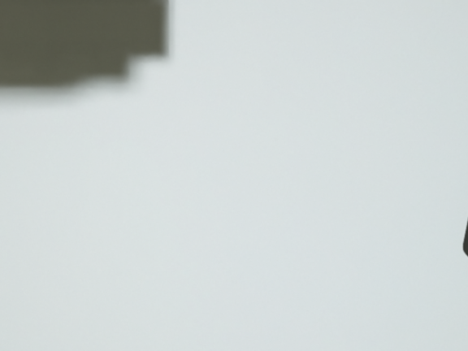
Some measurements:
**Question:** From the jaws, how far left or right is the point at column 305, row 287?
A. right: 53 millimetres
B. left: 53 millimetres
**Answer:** A. right: 53 millimetres

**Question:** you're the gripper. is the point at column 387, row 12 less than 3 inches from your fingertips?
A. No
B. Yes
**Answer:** A. No

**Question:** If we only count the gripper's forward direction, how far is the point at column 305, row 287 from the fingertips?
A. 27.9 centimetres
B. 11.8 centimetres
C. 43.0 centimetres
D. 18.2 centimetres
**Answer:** B. 11.8 centimetres

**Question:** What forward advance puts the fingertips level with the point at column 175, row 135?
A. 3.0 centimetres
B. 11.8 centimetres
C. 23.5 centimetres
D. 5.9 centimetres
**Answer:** B. 11.8 centimetres

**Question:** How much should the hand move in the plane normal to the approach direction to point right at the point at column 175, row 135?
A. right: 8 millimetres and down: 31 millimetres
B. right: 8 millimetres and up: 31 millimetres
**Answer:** A. right: 8 millimetres and down: 31 millimetres

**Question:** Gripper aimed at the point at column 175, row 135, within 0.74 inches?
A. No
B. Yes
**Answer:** A. No

